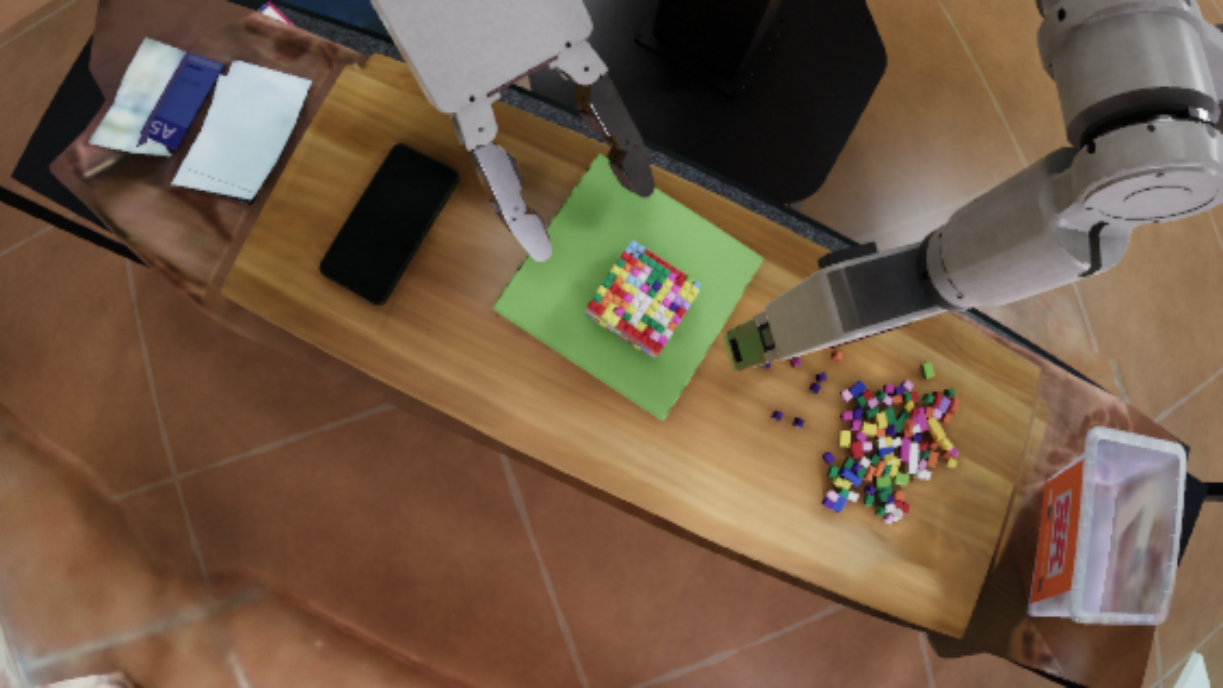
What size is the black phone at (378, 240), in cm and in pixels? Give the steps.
Actual size ≈ 16.3 cm
Opposite edges: (349, 289), (429, 156)
Size in the image = sqrt((429 - 349)^2 + (289 - 156)^2) = 155 px
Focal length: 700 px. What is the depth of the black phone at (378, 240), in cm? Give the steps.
Depth = focal length * actual size / size in the image = 700 * 16.3 / 155 = 73.6 cm
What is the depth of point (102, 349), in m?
1.217
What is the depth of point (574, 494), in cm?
114.0
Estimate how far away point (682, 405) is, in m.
0.681
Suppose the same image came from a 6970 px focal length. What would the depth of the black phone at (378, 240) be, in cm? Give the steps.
Depth = focal length * actual size / size in the image = 6970 * 16.3 / 155 = 733.0 cm
